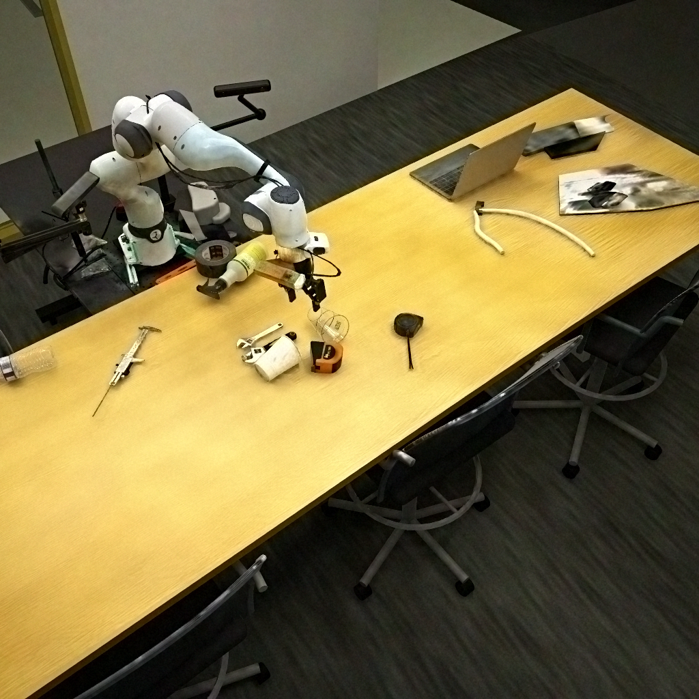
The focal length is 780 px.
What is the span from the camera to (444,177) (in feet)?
8.85

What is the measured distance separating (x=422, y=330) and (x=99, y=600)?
1.08 metres

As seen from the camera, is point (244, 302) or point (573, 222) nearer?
point (244, 302)

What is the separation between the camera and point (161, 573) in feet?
5.46

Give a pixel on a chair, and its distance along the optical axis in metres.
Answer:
(389, 475), 2.060 metres

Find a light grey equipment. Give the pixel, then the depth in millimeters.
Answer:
(195, 202), 2703 millimeters

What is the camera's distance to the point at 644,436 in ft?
9.66

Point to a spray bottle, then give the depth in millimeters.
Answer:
(253,256), 2327 millimeters

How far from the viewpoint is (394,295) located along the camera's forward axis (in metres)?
2.29

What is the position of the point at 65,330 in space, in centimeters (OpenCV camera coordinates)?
(-80.7, -5.5, 220.1)

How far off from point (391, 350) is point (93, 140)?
1776mm

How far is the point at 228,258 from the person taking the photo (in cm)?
234.0

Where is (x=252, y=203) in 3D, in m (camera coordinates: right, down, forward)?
(-0.236, -0.356, 1.893)

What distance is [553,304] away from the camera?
225.0 cm

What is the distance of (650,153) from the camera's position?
9.215 feet

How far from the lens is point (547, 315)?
2.22 metres

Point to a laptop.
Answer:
[471,164]

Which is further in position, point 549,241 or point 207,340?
point 549,241

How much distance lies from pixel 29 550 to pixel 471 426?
1.16 meters

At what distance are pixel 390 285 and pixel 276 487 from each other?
0.78 meters

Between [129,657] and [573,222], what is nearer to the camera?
[129,657]
